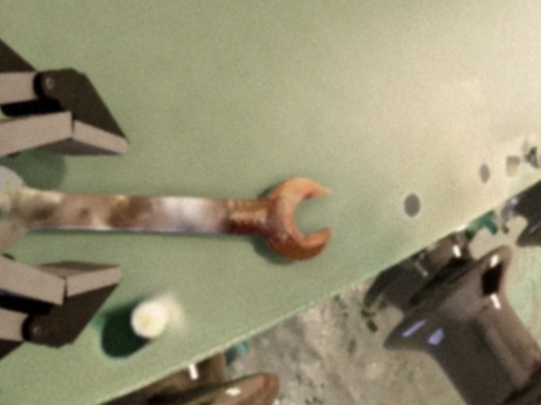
Point (170, 220) — depth (centimeters)? Round it. Digits only. 18
How far are the long wrench near (46, 213) and point (16, 89) from each other (centimeters)? Round it. Digits only. 7
Point (89, 207) to point (170, 220), how far (centimeters)? Round it. Digits only. 4
From where this photo was taken, how far away is the long wrench near (46, 213) (centimeters)? Round it. Digits only. 16
I'd like the distance from the camera to point (60, 301). (Unit: centimeters) Round it. Digits only. 12
